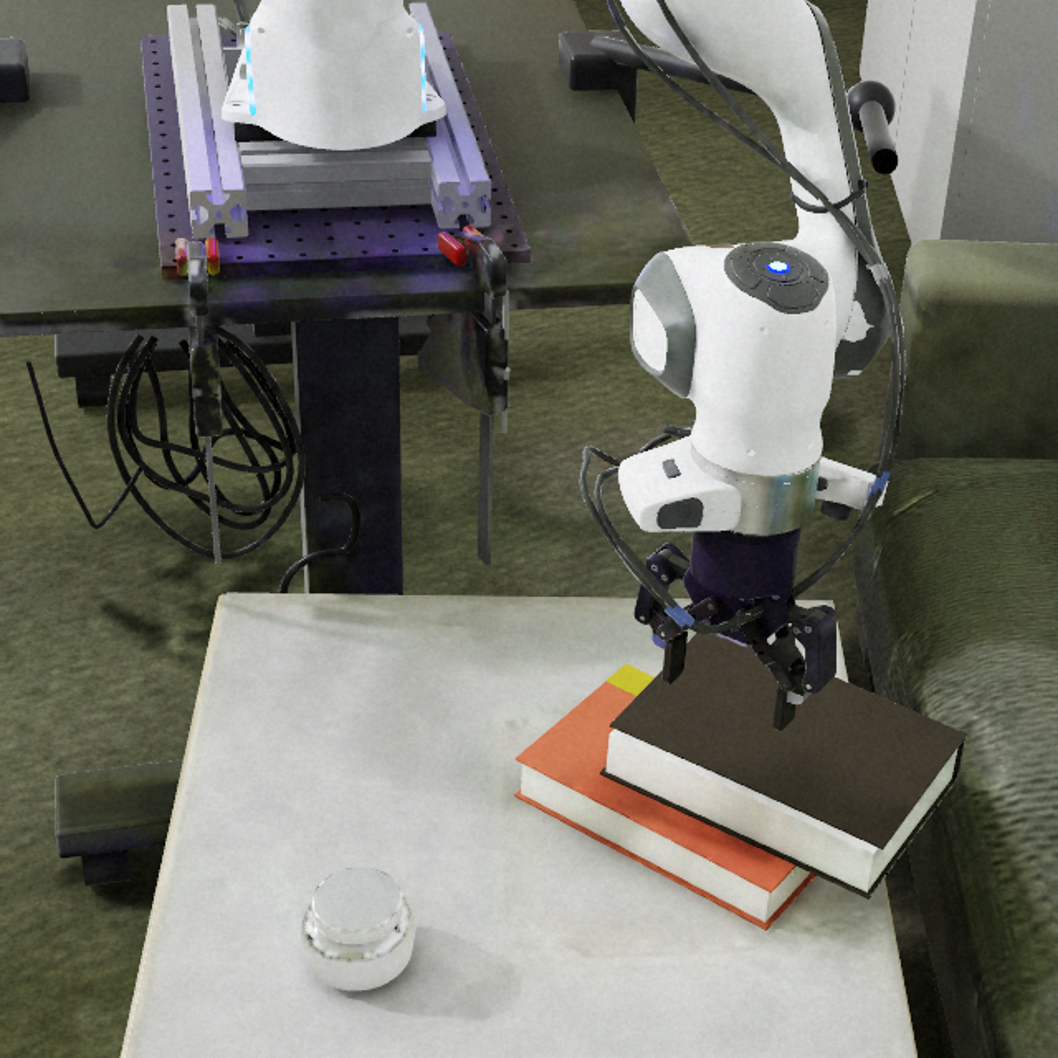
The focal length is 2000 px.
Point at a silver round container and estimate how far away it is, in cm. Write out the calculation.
Position in the image: (346, 976)
Endpoints: (304, 950), (414, 938)
Size in pixels = sqrt((414 - 304)**2 + (950 - 938)**2) = 111 px
Actual size ~ 7.7 cm
Depth = focal length * actual size / size in pixels = 2000 * 7.7 / 111 = 138.7 cm
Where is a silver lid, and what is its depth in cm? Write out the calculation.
Position in the image: (344, 903)
Endpoints: (312, 905), (402, 905)
Size in pixels = 402 - 312 = 90 px
Actual size ~ 6.3 cm
Depth = focal length * actual size / size in pixels = 2000 * 6.3 / 90 = 140.0 cm
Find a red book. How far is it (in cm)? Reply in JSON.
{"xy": [739, 868], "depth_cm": 152.0}
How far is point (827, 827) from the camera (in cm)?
150.6
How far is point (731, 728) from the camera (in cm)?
157.7
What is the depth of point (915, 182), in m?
3.315
